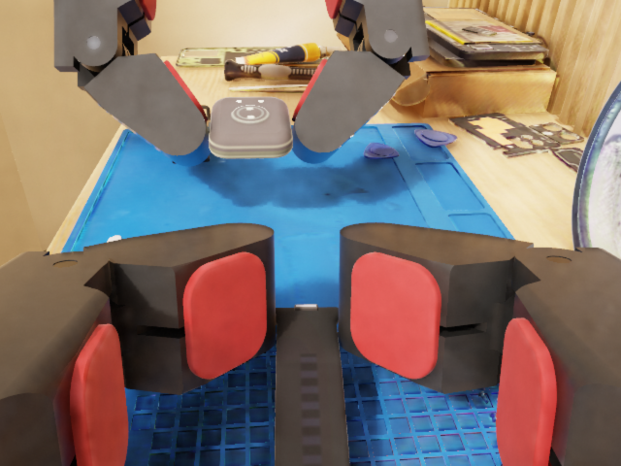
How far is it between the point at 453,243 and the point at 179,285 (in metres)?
0.080

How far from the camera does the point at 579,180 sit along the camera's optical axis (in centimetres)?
25.1

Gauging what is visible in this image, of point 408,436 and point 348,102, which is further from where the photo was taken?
point 348,102

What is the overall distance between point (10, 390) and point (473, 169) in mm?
317

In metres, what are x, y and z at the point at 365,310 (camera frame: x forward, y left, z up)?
(0.160, -0.016, -0.023)

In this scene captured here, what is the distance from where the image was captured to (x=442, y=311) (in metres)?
0.144

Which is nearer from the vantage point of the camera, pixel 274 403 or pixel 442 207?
pixel 274 403

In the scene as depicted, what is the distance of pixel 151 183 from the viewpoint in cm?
31.9

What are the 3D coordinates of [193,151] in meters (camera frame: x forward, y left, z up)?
(0.242, 0.053, 0.037)

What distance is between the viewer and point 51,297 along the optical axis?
11.3 cm

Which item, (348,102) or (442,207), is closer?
(348,102)

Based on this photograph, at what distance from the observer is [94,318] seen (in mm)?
107

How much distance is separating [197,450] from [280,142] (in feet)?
0.435

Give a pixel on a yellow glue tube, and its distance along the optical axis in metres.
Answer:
(294, 52), 0.527 metres

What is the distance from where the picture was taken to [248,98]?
0.871 feet

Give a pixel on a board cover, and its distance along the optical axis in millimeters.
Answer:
(490, 132), 396 millimeters

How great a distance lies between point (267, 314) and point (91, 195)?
17.9cm

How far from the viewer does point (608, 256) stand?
0.141 metres

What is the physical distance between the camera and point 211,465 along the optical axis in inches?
6.52

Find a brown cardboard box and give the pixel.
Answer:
(499, 89)
